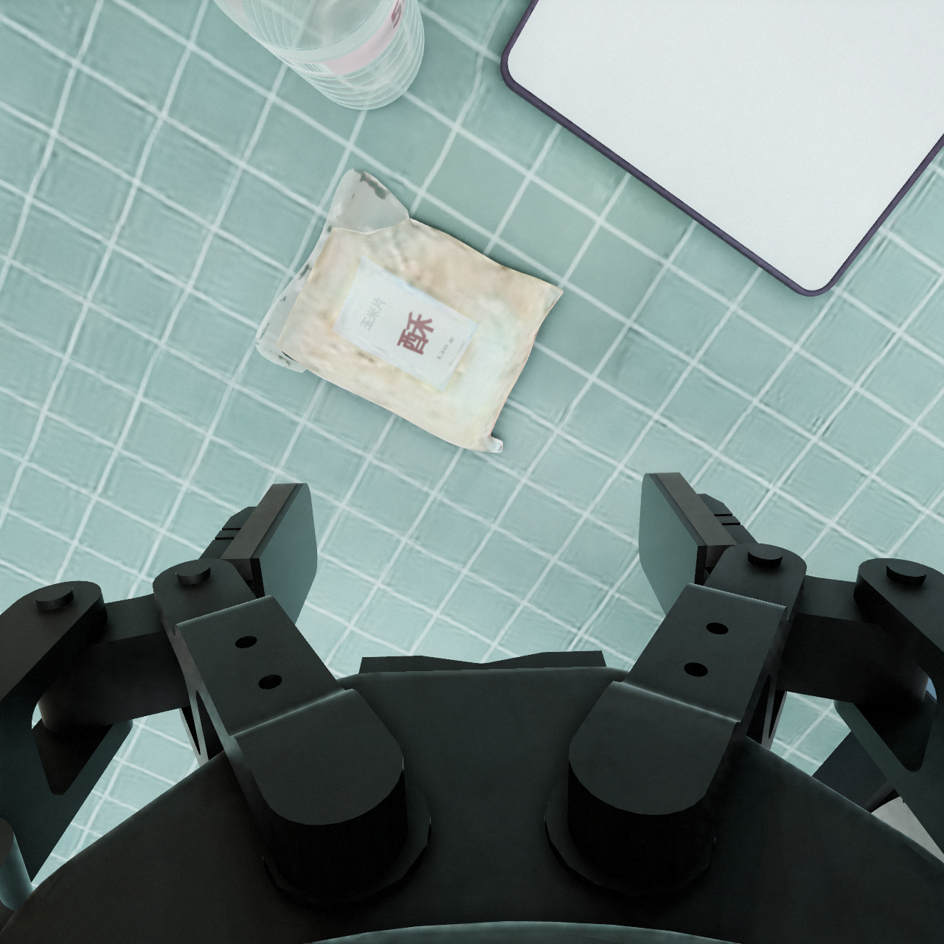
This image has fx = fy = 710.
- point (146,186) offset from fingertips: Left 18.0 centimetres, up 7.3 centimetres, forward 28.1 centimetres.
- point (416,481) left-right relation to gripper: Left.
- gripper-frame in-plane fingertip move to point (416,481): Left 3.5 centimetres, down 10.2 centimetres.
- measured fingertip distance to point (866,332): 36.3 centimetres.
